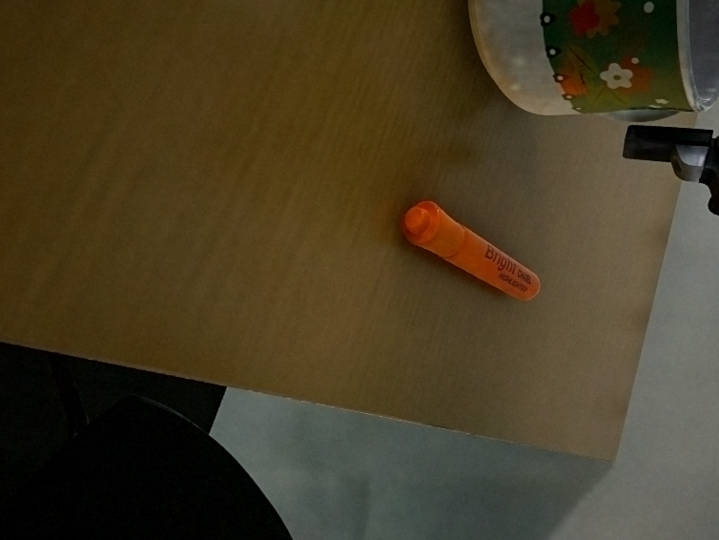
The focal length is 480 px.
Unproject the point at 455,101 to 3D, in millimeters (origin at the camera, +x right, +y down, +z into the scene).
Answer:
(45, -80, 228)

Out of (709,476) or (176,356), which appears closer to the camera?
(176,356)

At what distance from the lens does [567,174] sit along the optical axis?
33.7 cm

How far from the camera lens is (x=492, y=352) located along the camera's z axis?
0.290m

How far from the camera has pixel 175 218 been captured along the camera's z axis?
13.7cm

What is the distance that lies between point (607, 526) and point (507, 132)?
48.5 centimetres

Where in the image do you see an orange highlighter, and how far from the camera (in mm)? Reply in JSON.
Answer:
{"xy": [519, 280], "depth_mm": 263}

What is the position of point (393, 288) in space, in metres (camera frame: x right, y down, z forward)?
(0.015, 0.008, 0.213)

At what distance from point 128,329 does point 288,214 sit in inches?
2.47

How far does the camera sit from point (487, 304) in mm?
278

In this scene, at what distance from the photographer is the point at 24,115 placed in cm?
10.8

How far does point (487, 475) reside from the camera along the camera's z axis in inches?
24.77

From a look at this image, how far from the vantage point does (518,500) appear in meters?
0.596

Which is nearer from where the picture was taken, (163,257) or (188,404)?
(163,257)

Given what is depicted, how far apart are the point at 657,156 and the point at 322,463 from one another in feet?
2.288

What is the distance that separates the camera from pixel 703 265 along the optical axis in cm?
55.9

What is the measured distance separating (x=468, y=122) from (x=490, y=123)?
0.022 m

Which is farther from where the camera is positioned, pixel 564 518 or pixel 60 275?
pixel 564 518
